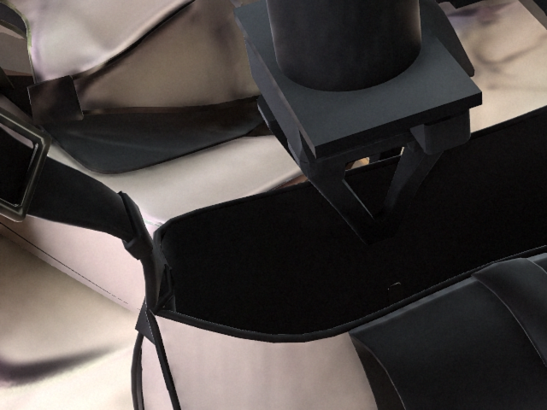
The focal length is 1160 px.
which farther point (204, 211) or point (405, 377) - Point (204, 211).
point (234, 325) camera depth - 50.7 cm.
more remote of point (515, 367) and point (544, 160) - Point (544, 160).
